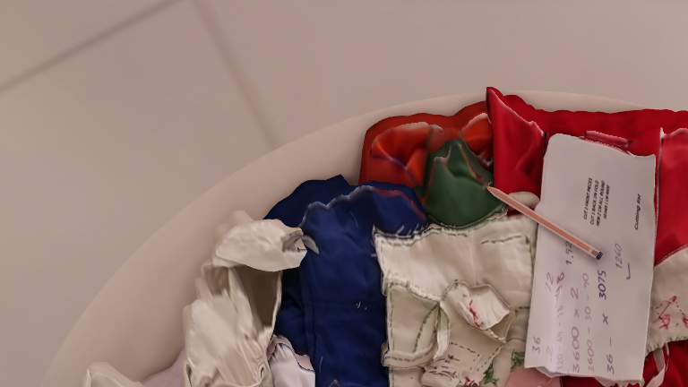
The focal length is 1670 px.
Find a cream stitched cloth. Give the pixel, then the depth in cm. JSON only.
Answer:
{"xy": [463, 348], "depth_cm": 154.8}

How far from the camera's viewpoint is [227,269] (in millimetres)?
1533

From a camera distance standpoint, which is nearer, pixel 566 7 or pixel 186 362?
pixel 186 362

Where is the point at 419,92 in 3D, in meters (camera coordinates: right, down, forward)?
(0.104, -0.139, 2.304)

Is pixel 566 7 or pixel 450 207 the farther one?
pixel 566 7

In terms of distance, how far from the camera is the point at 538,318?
1531 millimetres

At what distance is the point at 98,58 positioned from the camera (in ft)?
7.682

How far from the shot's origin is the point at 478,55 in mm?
2306

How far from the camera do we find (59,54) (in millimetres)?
2346

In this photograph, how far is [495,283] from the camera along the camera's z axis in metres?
1.551

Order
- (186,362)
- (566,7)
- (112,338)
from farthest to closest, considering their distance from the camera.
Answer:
(566,7)
(112,338)
(186,362)

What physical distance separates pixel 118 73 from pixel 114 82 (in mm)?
14

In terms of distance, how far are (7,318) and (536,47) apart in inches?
32.17

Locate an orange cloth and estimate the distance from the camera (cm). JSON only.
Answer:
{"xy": [391, 161], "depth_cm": 158.8}

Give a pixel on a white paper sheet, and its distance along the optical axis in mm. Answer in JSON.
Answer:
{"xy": [607, 199], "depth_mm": 1540}

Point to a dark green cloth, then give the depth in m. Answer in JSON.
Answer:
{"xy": [446, 168], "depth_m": 1.563}

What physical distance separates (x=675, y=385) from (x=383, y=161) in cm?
34.3

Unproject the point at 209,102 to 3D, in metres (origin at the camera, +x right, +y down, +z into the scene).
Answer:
(-0.187, -0.126, 2.321)

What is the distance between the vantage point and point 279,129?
2.309 metres

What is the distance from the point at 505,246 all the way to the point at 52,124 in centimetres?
97.3

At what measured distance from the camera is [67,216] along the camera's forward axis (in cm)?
231.0
